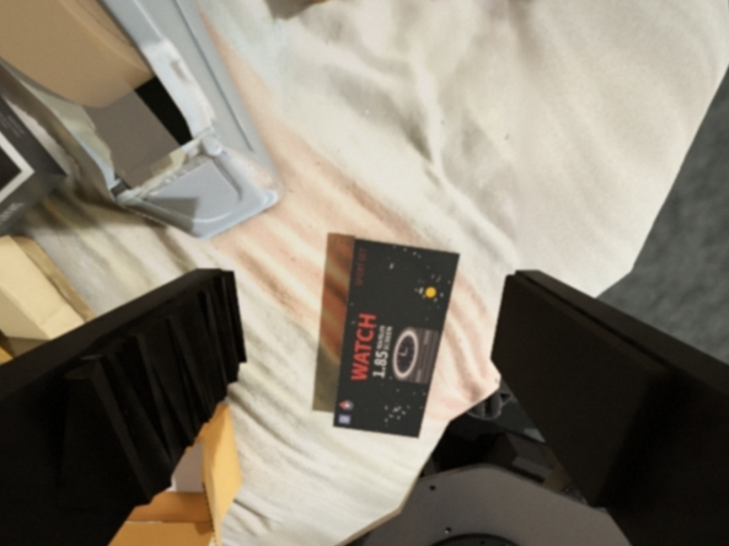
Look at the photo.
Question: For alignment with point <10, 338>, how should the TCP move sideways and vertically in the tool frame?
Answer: left: 14.5 in, down: 4.5 in

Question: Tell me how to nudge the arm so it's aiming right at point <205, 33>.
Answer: left: 5.0 in, up: 5.6 in

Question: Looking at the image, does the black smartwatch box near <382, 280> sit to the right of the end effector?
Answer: yes

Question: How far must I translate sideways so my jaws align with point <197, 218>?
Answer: left: 5.7 in

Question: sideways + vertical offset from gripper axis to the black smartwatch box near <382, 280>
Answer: right: 0.5 in, down: 1.9 in

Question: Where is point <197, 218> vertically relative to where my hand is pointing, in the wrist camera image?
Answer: up: 0.2 in

